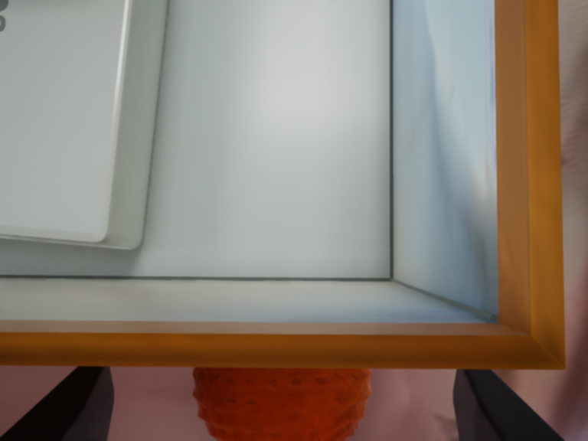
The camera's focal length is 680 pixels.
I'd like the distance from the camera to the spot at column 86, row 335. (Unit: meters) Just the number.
0.061
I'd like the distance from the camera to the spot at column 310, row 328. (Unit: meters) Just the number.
0.066
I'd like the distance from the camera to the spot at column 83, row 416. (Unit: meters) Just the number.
0.111
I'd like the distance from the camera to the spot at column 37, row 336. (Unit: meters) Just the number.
0.061
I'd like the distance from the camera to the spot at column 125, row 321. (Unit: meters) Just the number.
0.071
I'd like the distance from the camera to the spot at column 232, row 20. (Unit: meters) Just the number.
0.179
